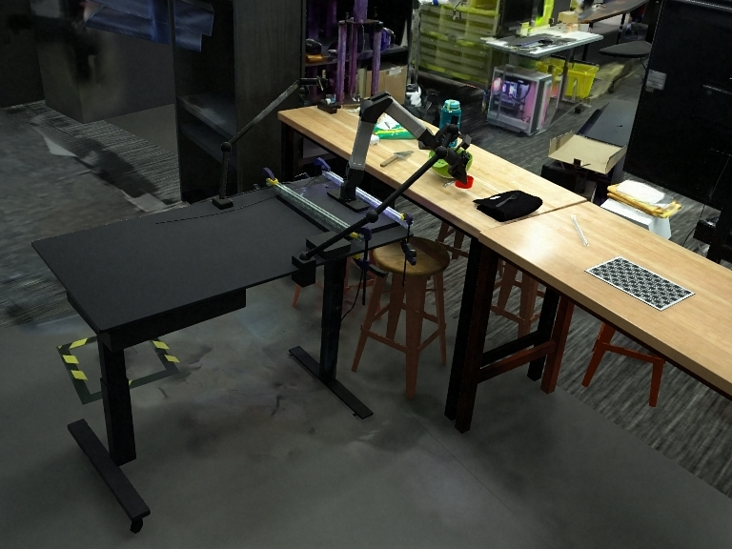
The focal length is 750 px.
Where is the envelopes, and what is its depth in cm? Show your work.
Pixel: (631, 193)
Edge pixels: (613, 185), (674, 211)
Size in the image = sqrt((674 - 613)^2 + (211 - 185)^2) = 66 px
Physical size: about 37.5 cm
Distance = focal length * physical size / size in the image = 750 * 37.5 / 66 = 426.1 cm
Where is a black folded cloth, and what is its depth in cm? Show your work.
Pixel: (512, 212)
Edge pixels: (482, 212), (539, 198)
Size in the image = sqrt((539 - 482)^2 + (212 - 198)^2) = 59 px
Physical size: about 23.4 cm
Distance = focal length * physical size / size in the image = 750 * 23.4 / 59 = 297.5 cm
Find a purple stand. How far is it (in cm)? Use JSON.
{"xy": [351, 97], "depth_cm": 398.7}
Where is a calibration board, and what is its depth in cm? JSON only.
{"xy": [612, 273], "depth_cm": 254.4}
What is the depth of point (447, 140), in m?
2.386
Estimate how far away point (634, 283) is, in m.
2.490
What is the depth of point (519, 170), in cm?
332.5
